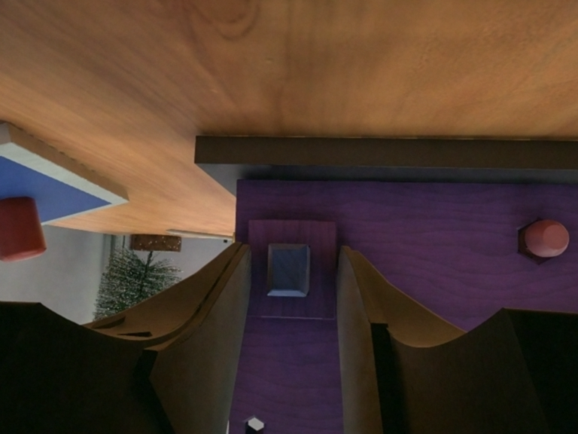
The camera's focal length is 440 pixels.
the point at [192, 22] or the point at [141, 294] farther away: The point at [141, 294]
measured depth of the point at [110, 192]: 234 millimetres
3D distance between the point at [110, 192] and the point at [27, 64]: 143 millimetres
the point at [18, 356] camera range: 33 millimetres
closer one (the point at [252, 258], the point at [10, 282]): The point at [252, 258]
